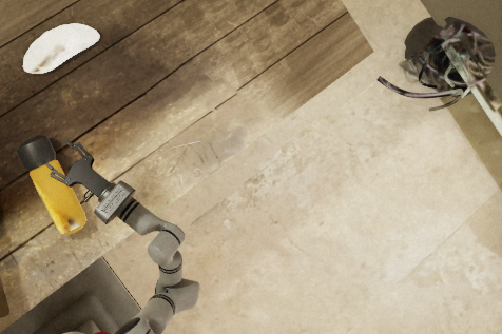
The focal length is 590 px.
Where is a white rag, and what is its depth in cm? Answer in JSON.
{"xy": [46, 47], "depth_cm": 160.6}
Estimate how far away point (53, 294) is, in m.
2.13
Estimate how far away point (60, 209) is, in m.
1.54
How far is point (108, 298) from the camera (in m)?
2.19
